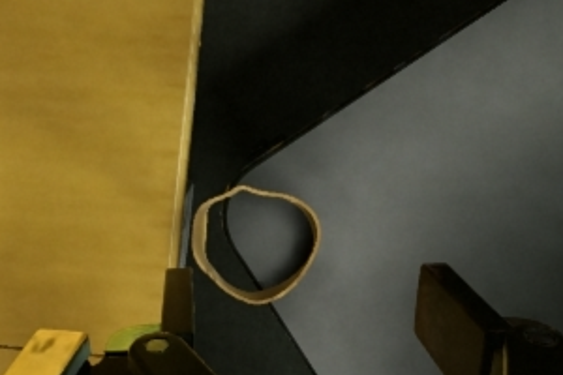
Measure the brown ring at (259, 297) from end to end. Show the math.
Physical span ~ 4.2 cm
Endpoints: (197, 213), (307, 268)
Apparent span = sqrt((307 - 197)**2 + (268 - 213)**2) = 123 px
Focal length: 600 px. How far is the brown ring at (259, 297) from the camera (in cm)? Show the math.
Depth = focal length * physical span / apparent span = 600 * 4.2 / 123 = 20.5 cm
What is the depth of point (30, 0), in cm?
20.9
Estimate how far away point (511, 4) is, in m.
0.21
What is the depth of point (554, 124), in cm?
21.2
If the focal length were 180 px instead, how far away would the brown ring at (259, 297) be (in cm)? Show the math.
Depth = focal length * physical span / apparent span = 180 * 4.2 / 123 = 6.1 cm
